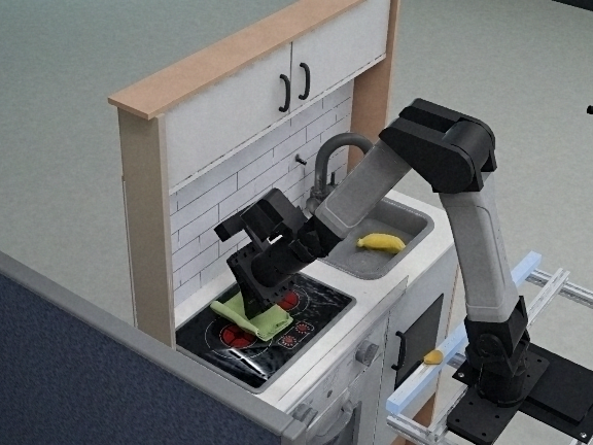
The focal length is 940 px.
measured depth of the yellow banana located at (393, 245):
180 cm
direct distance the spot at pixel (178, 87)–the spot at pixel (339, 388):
59 cm
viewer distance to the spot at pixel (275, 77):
143 cm
